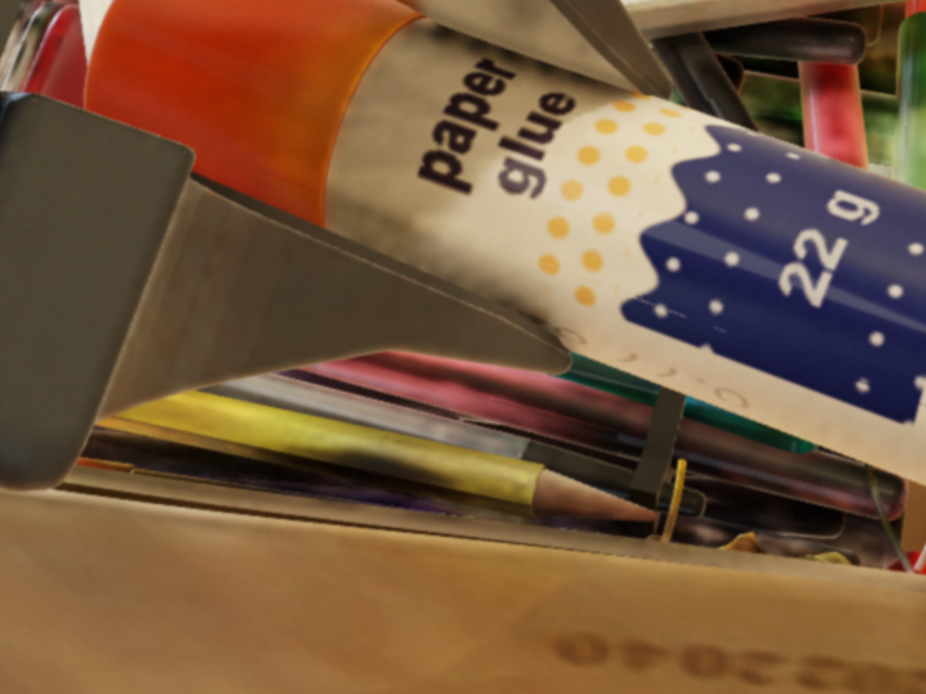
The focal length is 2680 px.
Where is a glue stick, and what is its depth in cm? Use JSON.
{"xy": [913, 325], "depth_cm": 23.5}
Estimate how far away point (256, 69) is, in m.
0.252
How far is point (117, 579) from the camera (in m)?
0.343
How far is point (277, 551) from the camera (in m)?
0.330
